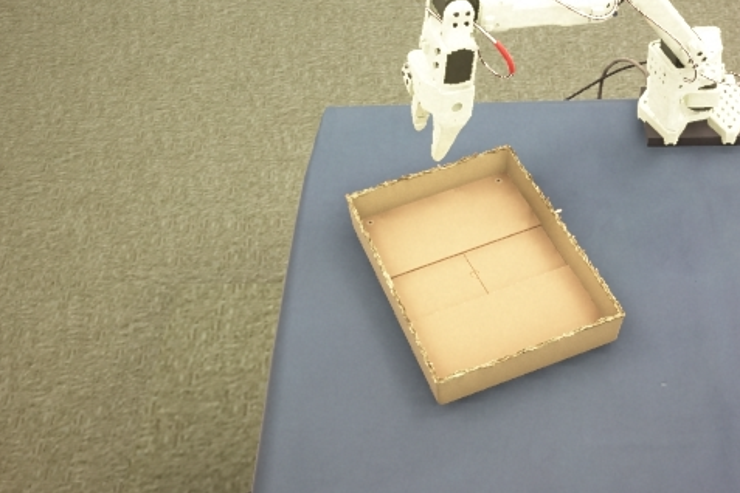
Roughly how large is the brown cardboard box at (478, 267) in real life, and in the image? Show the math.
Real size: about 17.5 cm
Edge pixels: (392, 309), (566, 226)
Apparent size = sqrt((566 - 392)^2 + (309 - 226)^2) = 193 px
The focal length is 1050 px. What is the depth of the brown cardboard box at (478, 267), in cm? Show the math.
Depth = focal length * real size / apparent size = 1050 * 17.5 / 193 = 95.2 cm
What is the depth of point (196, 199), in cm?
209.4
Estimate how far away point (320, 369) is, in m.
0.890
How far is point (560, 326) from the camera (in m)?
0.890
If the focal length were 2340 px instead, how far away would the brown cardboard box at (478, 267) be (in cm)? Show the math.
Depth = focal length * real size / apparent size = 2340 * 17.5 / 193 = 212.2 cm
